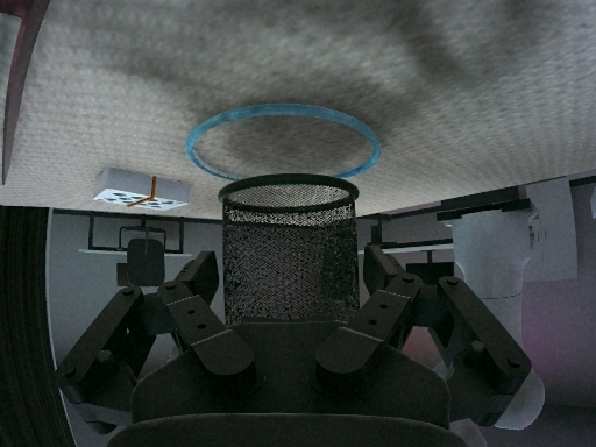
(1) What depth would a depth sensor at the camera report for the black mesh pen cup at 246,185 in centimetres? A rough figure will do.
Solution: 14
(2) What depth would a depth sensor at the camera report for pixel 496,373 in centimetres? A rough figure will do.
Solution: 5
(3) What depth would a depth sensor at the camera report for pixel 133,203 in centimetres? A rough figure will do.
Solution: 23
